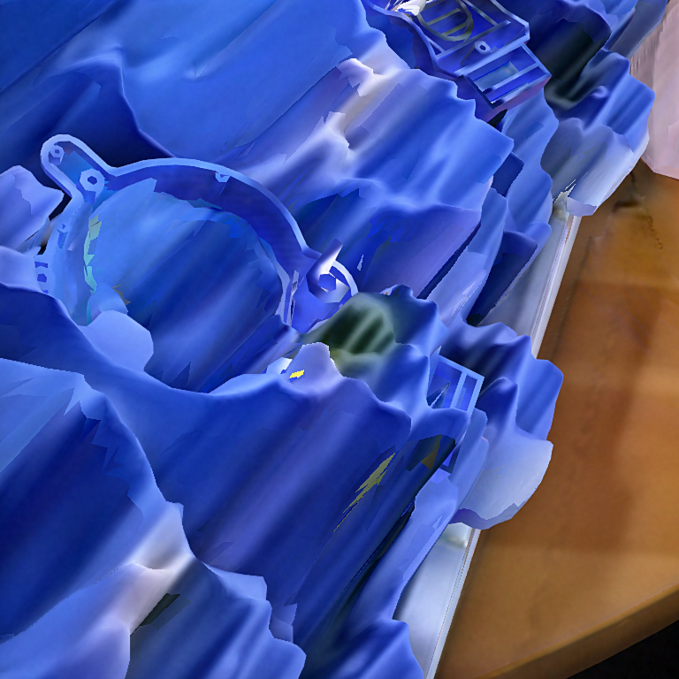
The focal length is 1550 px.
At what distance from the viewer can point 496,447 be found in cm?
36.6

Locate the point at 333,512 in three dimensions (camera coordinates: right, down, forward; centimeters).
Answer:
(-0.1, 3.5, 31.6)

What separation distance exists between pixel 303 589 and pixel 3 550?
0.065m

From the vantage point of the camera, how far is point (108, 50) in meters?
0.363

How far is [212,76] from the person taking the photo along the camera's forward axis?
0.370 m

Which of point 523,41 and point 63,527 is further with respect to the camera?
point 523,41

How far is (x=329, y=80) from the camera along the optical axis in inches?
14.08

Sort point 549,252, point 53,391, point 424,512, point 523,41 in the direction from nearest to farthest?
point 53,391
point 424,512
point 523,41
point 549,252

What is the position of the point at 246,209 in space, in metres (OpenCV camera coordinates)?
(-0.021, -0.029, 0.345)

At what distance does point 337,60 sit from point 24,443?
0.424 feet

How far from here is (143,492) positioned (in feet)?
0.955

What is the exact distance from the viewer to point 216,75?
1.213ft

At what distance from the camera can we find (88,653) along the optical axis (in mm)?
277

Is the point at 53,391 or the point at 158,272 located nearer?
the point at 53,391

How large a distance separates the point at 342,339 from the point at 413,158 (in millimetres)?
55

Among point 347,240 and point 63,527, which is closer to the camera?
point 63,527

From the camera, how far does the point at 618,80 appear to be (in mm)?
439

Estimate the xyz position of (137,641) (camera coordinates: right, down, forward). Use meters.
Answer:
(-0.037, 0.056, 0.287)

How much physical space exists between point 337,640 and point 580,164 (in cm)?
16.2

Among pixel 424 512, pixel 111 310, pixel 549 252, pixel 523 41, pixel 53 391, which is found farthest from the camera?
pixel 549 252

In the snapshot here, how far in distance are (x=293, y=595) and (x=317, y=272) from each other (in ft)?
0.222

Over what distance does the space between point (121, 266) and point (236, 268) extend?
2.5 cm

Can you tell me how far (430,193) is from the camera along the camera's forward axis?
0.358 m
